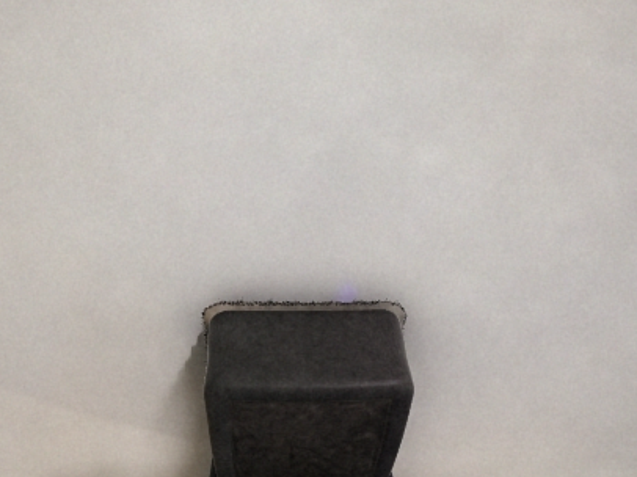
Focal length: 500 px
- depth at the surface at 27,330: 0.132 meters.
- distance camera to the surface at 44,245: 0.119 meters.
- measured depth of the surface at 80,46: 0.095 meters.
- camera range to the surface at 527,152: 0.114 meters.
